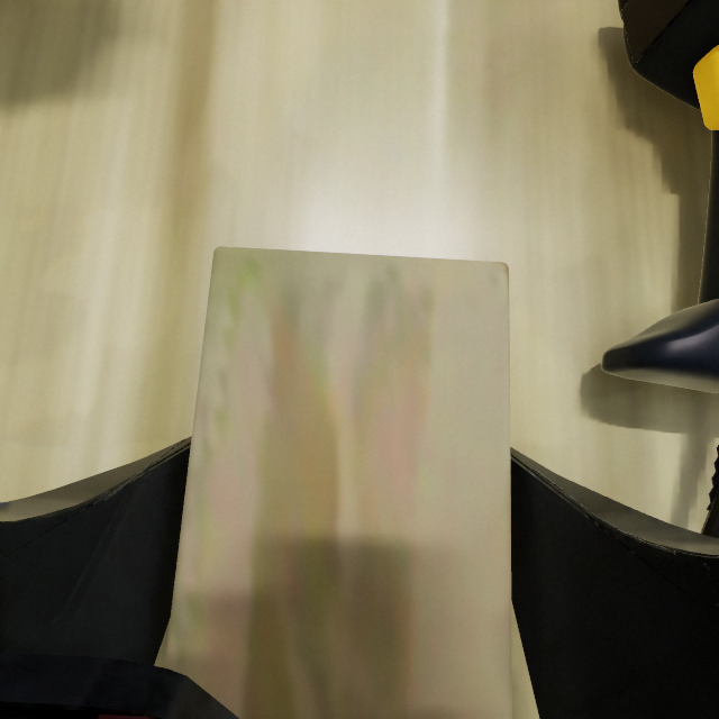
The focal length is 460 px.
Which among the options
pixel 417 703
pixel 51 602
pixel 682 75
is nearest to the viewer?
pixel 51 602

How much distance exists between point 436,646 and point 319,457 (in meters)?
0.050

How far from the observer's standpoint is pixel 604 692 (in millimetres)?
79

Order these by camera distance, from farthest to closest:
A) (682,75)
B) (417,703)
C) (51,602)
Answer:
(682,75) → (417,703) → (51,602)

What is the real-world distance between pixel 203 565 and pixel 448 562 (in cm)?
5.8

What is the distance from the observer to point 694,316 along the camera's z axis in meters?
0.146

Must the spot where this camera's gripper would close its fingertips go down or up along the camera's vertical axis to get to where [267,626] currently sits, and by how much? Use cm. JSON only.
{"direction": "down", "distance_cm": 3.9}

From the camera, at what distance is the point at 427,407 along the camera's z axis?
0.115 meters

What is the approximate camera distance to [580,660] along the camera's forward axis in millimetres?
87

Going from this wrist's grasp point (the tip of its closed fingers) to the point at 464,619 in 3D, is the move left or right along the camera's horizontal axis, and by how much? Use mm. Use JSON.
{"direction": "right", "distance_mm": 27}

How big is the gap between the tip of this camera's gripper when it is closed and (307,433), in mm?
33

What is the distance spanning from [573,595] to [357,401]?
0.061 meters

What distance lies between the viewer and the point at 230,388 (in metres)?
0.115

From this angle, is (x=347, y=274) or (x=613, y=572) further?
(x=347, y=274)

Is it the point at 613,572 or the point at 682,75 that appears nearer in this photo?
the point at 613,572

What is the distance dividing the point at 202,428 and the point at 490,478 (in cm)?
7.2

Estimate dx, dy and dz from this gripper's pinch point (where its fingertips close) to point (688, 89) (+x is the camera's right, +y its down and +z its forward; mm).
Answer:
(136, -132, 42)

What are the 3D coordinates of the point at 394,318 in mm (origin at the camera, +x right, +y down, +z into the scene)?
(9, -11, 119)

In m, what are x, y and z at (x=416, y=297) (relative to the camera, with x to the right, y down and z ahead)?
(0.015, -0.016, 0.120)

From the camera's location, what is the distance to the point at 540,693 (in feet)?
0.342

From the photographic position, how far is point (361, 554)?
0.355ft

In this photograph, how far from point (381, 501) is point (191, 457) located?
4.8cm

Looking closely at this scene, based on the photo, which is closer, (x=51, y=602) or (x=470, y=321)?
(x=51, y=602)

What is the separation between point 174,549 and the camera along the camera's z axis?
11.9cm

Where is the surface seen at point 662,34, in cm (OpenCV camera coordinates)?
(11.6, -12.5, 17.5)

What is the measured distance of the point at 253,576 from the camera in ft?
0.350

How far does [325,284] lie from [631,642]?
0.313 feet
